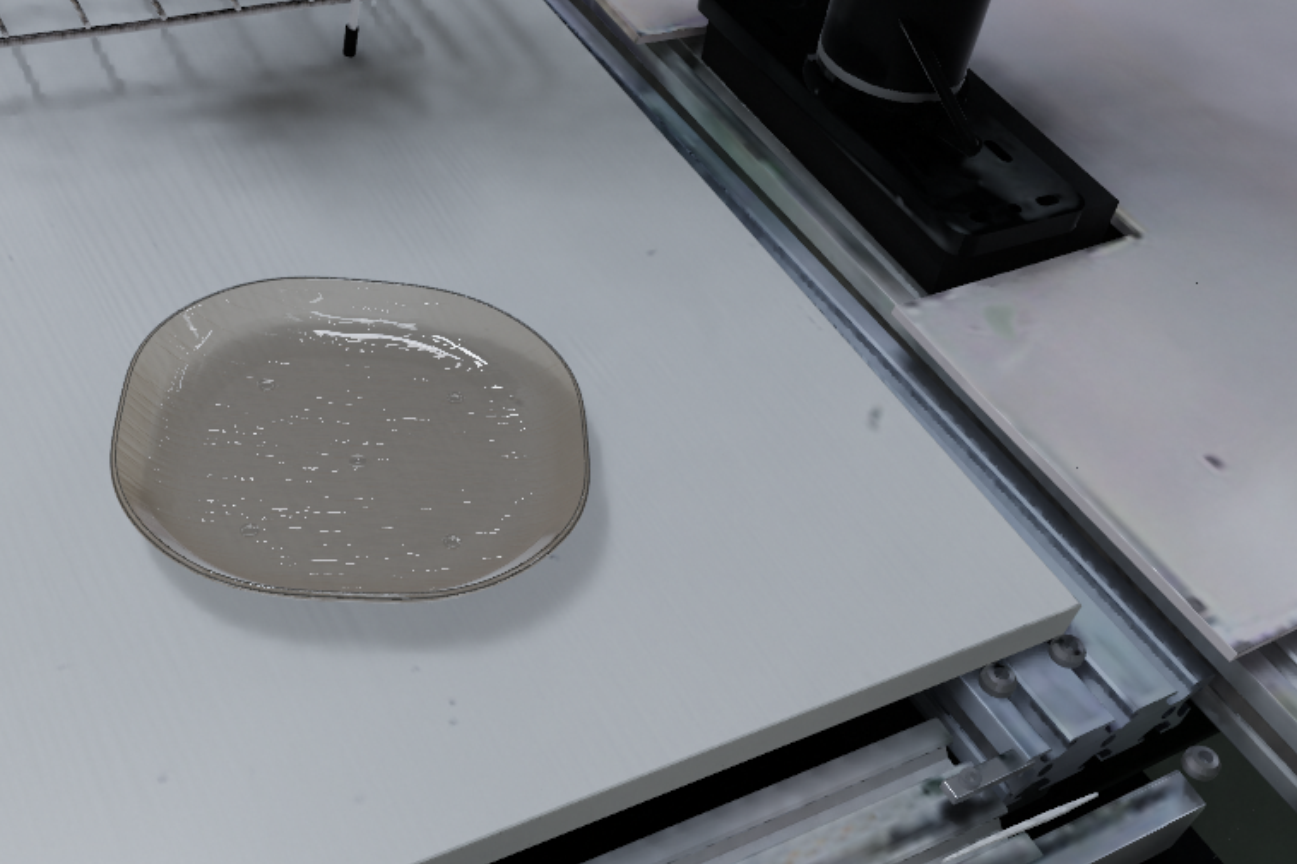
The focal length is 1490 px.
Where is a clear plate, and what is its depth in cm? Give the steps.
Pixel: (375, 495)
Opposite edges: (113, 430), (588, 450)
Apparent size = √((588 - 113)² + (450 - 430)²) = 475 px
True size ≈ 14.7 cm
Distance from the camera = focal length · true size / apparent size = 1490 · 14.7 / 475 = 46.1 cm
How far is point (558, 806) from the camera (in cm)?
41.7
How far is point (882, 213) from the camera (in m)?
0.613
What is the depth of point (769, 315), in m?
0.572
